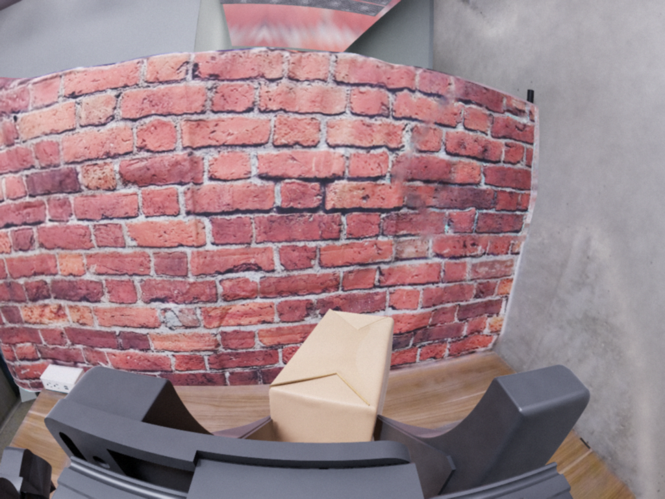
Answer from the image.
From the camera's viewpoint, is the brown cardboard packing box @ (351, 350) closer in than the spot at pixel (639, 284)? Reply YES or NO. YES
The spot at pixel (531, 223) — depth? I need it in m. 0.805 m
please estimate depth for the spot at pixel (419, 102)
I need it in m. 0.628 m
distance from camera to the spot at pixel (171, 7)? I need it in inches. 35.7 in
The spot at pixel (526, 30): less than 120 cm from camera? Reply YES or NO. YES
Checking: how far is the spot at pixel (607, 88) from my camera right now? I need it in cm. 47.5 cm
